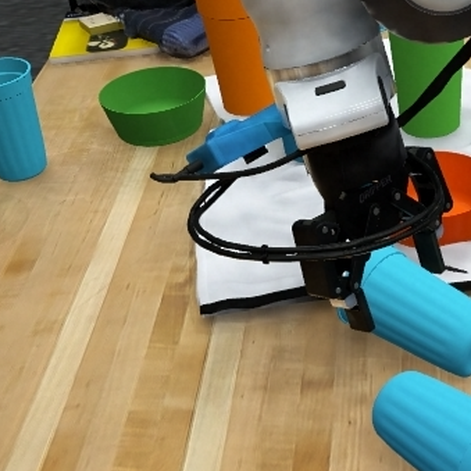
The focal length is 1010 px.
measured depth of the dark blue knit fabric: 130 centimetres.
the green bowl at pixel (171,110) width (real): 11 centimetres.
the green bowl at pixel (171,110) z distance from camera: 109 centimetres.
